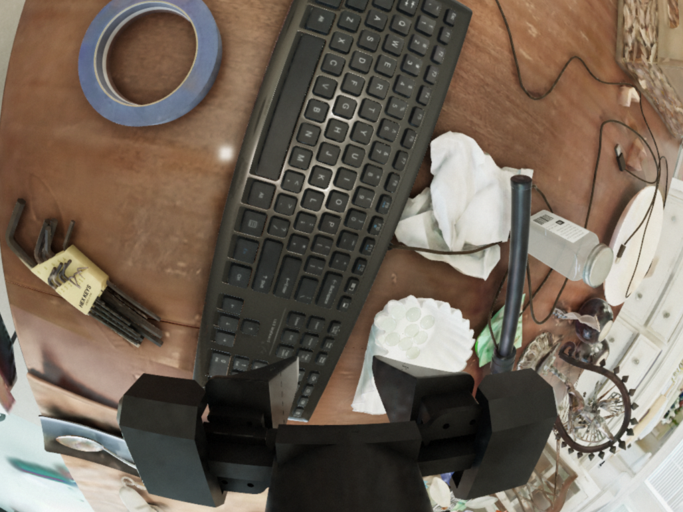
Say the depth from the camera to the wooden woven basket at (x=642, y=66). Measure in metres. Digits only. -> 0.252
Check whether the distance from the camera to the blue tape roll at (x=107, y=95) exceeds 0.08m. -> yes
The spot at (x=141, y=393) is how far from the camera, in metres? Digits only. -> 0.104
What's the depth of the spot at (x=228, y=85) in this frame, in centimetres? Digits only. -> 21.2
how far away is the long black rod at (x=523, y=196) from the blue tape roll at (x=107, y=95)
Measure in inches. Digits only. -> 13.2
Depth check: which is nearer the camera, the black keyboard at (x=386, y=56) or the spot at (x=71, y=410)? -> black keyboard at (x=386, y=56)
